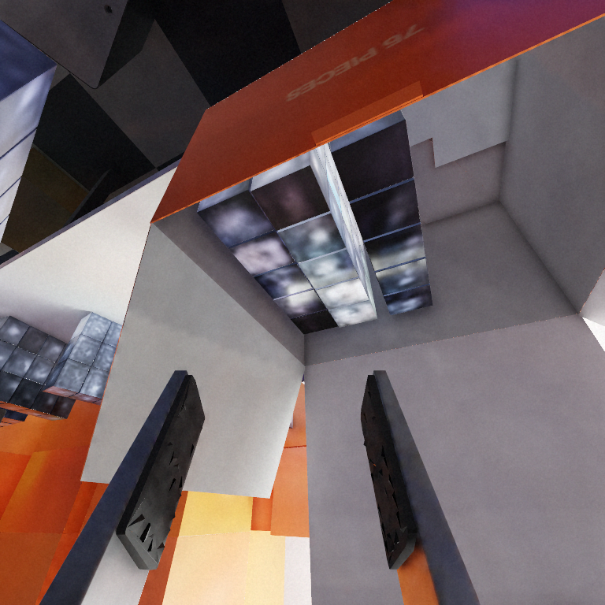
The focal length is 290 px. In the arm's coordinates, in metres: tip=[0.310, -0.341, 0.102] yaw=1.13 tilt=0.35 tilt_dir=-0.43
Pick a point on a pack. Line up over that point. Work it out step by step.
Pack: at (387, 201)
Spot straight below the gripper: (290, 182)
Error right in the image ≈ 0.066 m
Error up in the image ≈ -0.013 m
Image right, in the arm's axes = (cos(yaw), sin(yaw)) = (cos(1.13), sin(1.13)) = (0.427, 0.904)
Image up, in the arm's axes = (-sin(yaw), cos(yaw)) = (-0.904, 0.427)
Move = error right * image right + error up * image up = 0.066 * (0.427, 0.904) + (-0.013) * (-0.904, 0.427) = (0.040, 0.054) m
Goal = tip + move = (0.310, -0.341) + (0.040, 0.054) = (0.350, -0.287) m
Distance to move = sqrt(0.040^2 + 0.054^2) = 0.067 m
Lined up before moving (within 0.02 m)? 0.067 >= 0.02, so no
